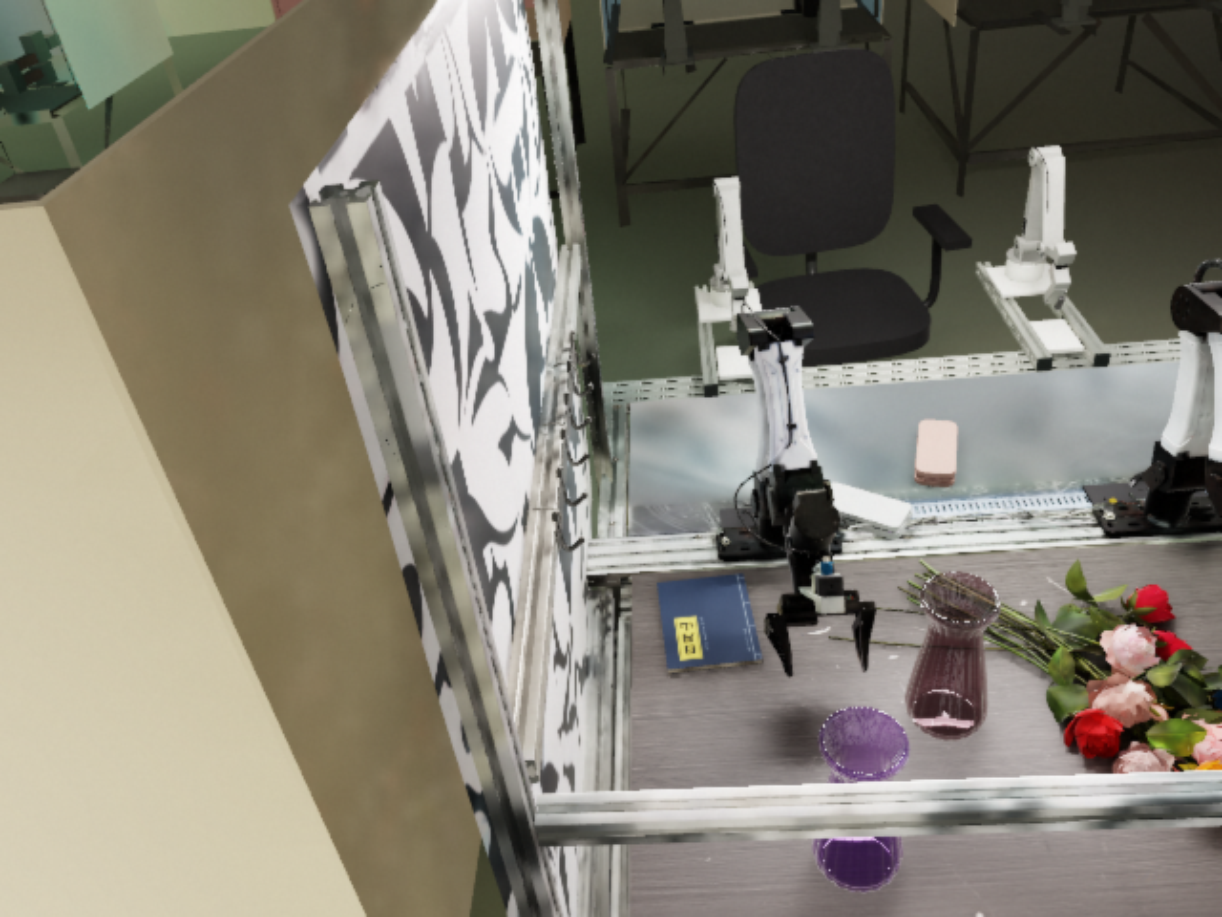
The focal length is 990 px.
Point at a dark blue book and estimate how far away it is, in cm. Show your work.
Pixel: (707, 637)
Endpoints: (662, 628), (754, 618)
Span in the image = sqrt((754 - 662)**2 + (628 - 618)**2) = 93 px
Real span ~ 13.9 cm
Distance = focal length * real span / span in the image = 990 * 13.9 / 93 = 148.0 cm
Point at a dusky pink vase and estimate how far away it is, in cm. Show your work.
Pixel: (940, 675)
Endpoints: (941, 741), (962, 573)
Span in the image = sqrt((962 - 941)**2 + (741 - 573)**2) = 169 px
Real span ~ 22.6 cm
Distance = focal length * real span / span in the image = 990 * 22.6 / 169 = 132.4 cm
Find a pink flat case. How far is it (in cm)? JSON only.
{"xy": [942, 447], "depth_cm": 176.4}
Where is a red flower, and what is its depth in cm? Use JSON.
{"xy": [1102, 742], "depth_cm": 124.2}
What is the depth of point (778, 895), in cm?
115.5
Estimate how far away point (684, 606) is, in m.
1.540
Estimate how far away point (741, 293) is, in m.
2.040
